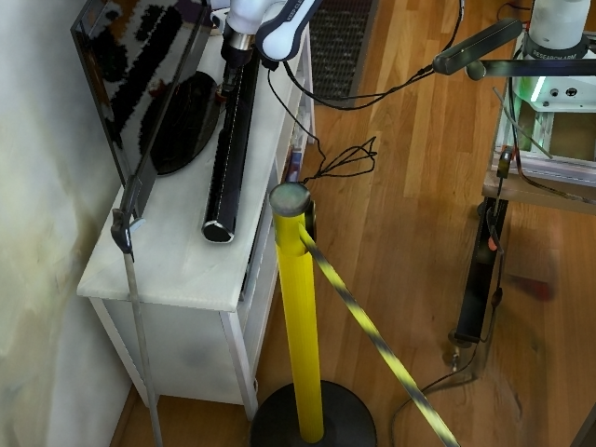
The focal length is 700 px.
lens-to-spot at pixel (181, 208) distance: 1.69 m
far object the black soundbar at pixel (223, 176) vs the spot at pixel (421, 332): The spot at pixel (421, 332)
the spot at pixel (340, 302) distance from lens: 2.23 m
